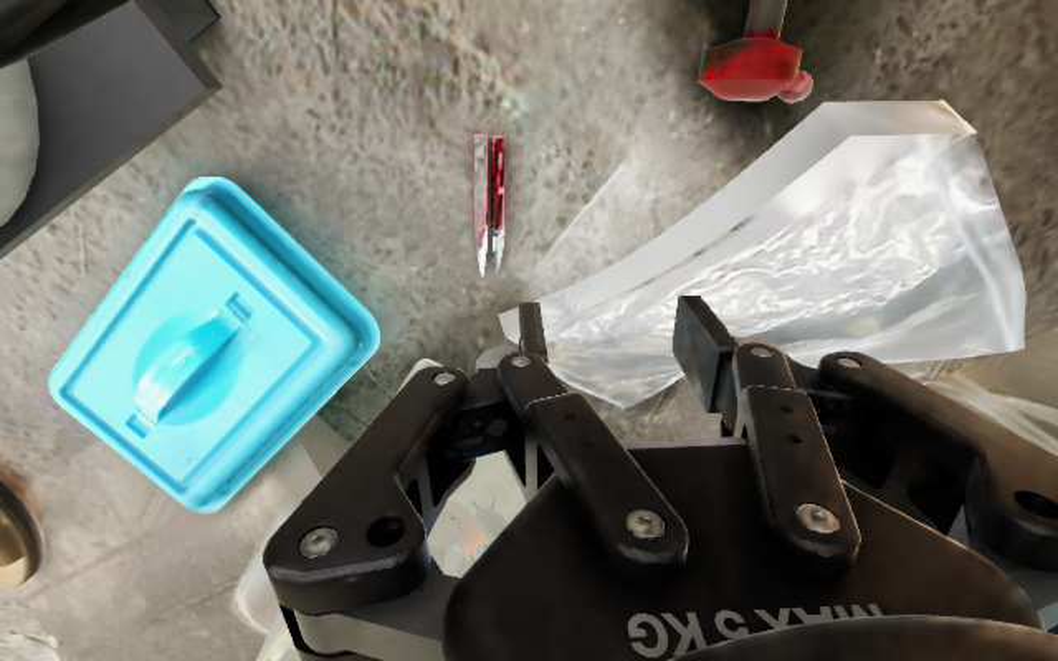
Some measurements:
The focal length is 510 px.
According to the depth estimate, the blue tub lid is 37.0cm from the camera.
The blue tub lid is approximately 16.9cm in width.
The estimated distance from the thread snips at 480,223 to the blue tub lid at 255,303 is 17.5cm.
